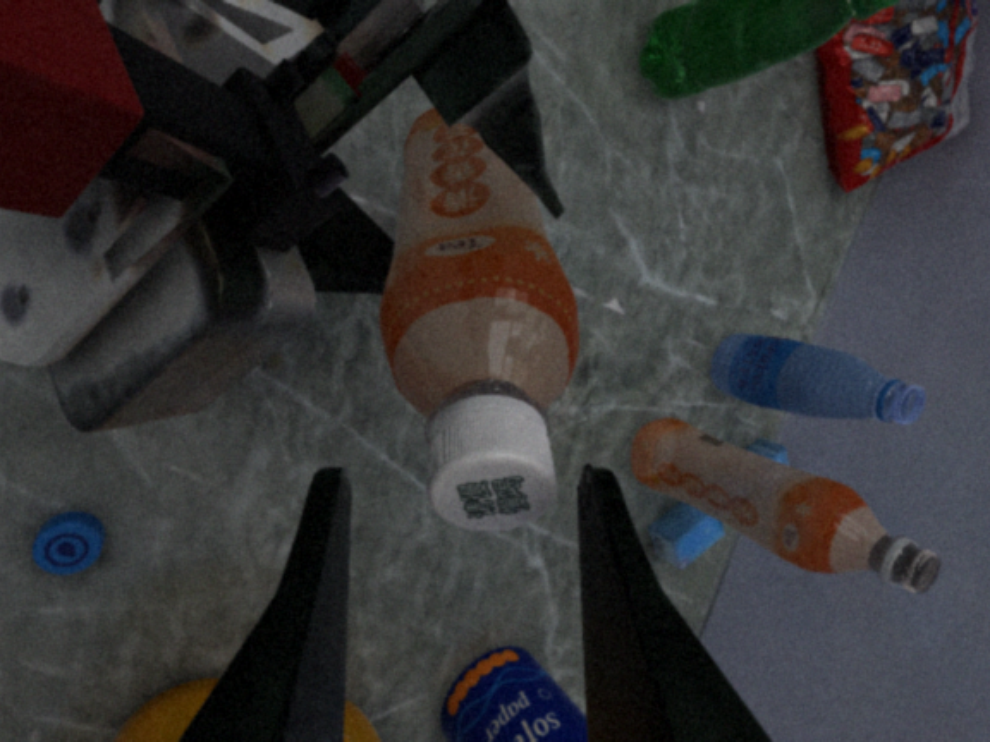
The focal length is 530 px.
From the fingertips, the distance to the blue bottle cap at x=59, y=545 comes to 11 in.
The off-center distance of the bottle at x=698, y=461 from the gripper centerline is 8 in right.
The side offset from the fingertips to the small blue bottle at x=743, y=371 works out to 10 in right.
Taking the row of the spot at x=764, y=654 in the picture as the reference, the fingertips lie above it.
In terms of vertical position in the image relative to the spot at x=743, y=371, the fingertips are further down.
